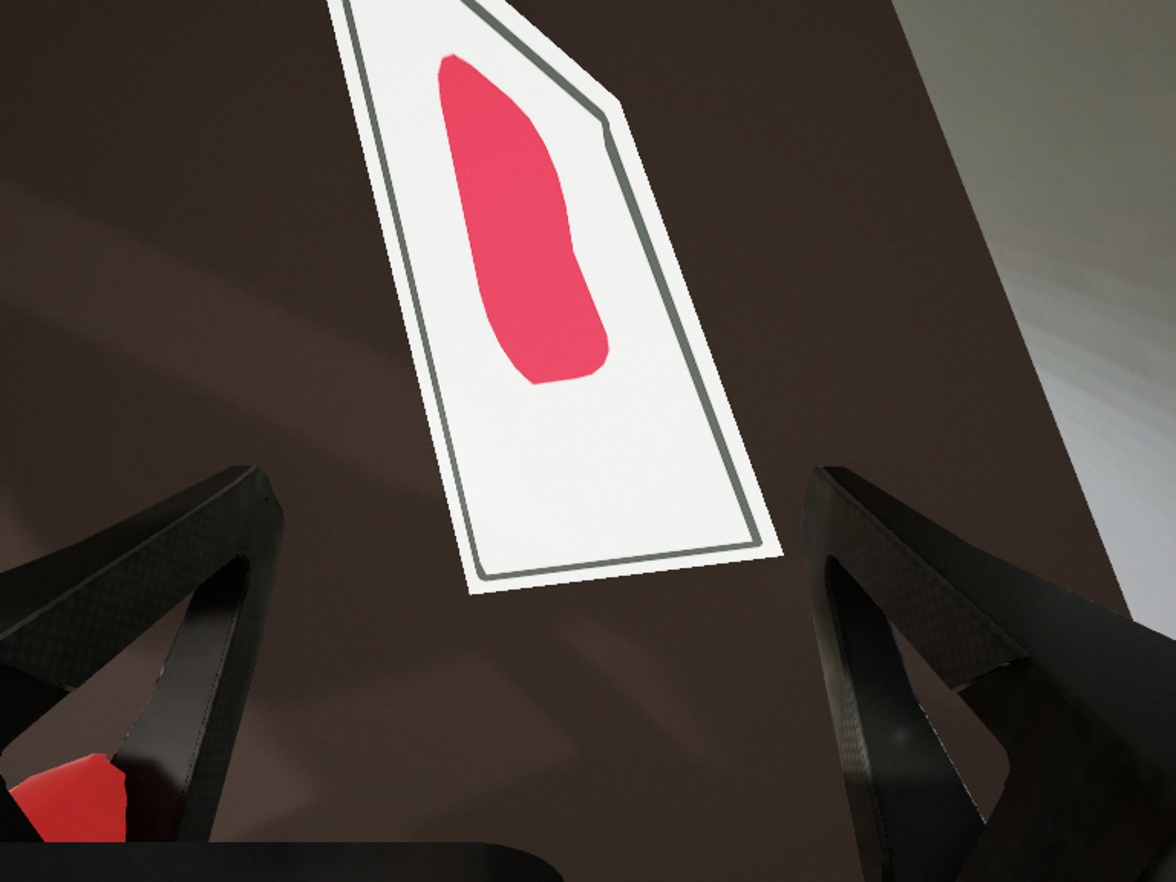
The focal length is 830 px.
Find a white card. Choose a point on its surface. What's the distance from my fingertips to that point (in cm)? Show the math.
Where the fingertips would meet: pixel (541, 499), depth: about 13.2 cm
White card: pixel (582, 394), depth: about 13.4 cm
Ahead = object depth - fingertip depth = 13.4 - 13.2 = 0.2 cm
Right of the fingertips: about 0.7 cm
Down from the fingertips: about -1.7 cm
Straight-line distance = sqrt(ahead^2 + right^2 + down^2) = sqrt(0.2^2 + 0.7^2 + (-1.7)^2) = 1.8 cm
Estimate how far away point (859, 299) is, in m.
0.131
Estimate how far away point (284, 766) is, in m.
0.165
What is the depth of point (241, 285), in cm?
13.1
